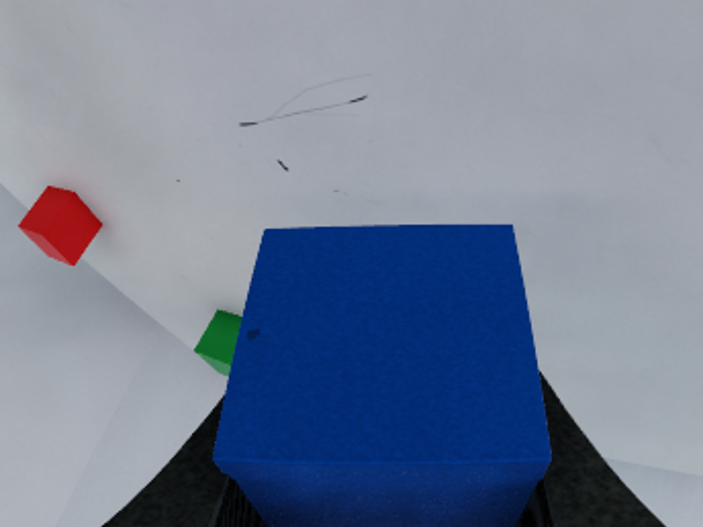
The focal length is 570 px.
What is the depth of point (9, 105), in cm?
33.8
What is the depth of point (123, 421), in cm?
77.0
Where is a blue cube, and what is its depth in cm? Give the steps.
Location: (377, 358)
Endpoints: (224, 390), (541, 390)
Apparent size = 541 - 224 = 317 px
Actual size ~ 4.9 cm
Depth = focal length * actual size / apparent size = 570 * 4.9 / 317 = 8.8 cm
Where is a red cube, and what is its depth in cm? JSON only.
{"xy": [68, 225], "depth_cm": 43.4}
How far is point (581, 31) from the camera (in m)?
0.150
